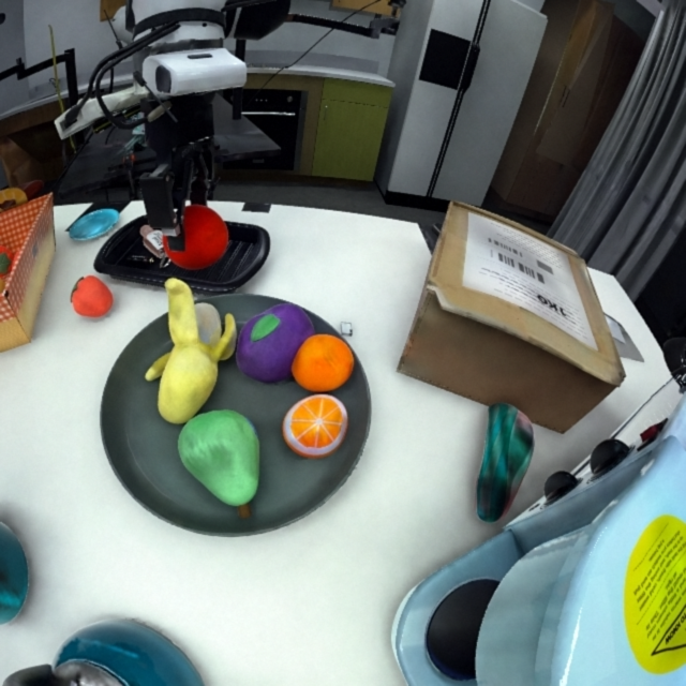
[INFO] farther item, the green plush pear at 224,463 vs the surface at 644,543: the green plush pear at 224,463
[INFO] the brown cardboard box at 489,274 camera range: 31.5 centimeters
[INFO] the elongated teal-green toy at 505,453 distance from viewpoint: 26.6 centimeters
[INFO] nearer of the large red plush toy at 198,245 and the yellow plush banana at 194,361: the yellow plush banana
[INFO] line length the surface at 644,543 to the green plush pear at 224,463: 24.6 centimeters
